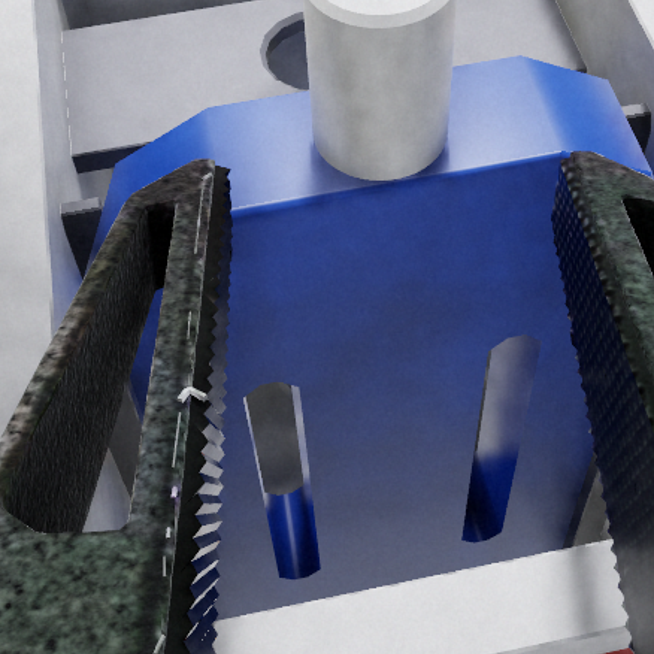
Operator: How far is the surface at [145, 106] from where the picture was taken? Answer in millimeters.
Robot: It's roughly 200 mm from the lens.
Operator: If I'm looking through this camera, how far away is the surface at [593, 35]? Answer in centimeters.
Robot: Roughly 19.5 cm from the viewpoint.
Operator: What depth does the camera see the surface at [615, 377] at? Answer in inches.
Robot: About 3.9 in from the camera.
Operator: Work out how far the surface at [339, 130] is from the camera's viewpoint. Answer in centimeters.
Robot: Somewhere near 14.0 cm.
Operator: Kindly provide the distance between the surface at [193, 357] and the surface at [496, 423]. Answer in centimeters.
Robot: roughly 14.9 cm
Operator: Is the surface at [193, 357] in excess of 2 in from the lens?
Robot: Yes.
